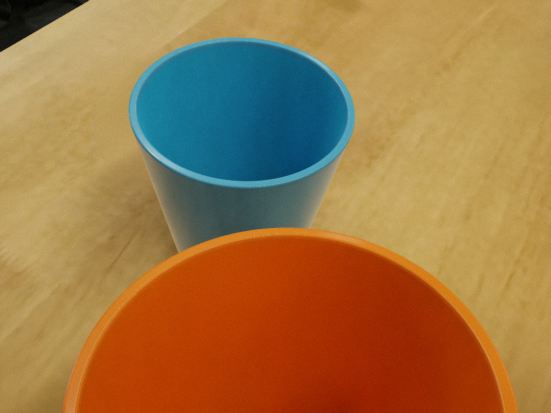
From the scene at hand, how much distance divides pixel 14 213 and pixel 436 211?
0.20 meters

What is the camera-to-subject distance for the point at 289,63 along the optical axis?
22.2cm

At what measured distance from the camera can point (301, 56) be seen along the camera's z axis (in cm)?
21.8

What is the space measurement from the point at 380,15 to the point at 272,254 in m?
0.30

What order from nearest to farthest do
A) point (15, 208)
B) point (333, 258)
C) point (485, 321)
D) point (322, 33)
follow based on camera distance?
point (333, 258) → point (485, 321) → point (15, 208) → point (322, 33)

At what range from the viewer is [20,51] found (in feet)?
1.11

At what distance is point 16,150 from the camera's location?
0.946ft

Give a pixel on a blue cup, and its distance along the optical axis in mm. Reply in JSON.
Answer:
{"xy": [226, 100], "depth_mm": 237}

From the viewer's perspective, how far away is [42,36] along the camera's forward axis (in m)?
0.35

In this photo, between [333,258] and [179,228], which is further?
[179,228]

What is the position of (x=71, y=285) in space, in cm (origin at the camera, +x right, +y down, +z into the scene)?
(-8.6, 3.3, 24.2)

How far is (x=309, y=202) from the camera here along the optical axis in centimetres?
19.6

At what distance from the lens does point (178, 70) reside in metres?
0.22

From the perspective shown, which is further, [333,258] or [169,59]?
[169,59]

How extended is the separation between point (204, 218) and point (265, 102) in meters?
0.07

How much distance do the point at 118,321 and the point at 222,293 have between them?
0.03 m

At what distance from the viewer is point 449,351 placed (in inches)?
4.54

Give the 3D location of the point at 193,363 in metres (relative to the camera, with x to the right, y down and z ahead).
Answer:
(-0.020, 0.038, 0.137)
